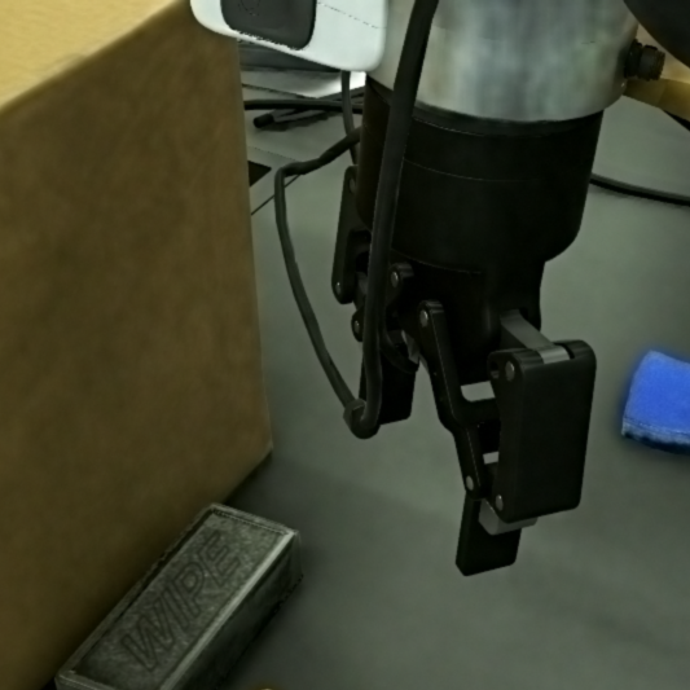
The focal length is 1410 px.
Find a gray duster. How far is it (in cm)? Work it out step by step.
Position in the image: (140, 647)
Edges: (131, 589), (234, 667)
Span in pixels = sqrt((234 - 131)**2 + (667 - 589)**2) = 129 px
Actual span ~ 5.8 cm
Depth = focal length * actual span / span in pixels = 1410 * 5.8 / 129 = 63.4 cm
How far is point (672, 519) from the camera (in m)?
0.724
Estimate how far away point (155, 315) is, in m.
0.604
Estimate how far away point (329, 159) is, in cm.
58.6
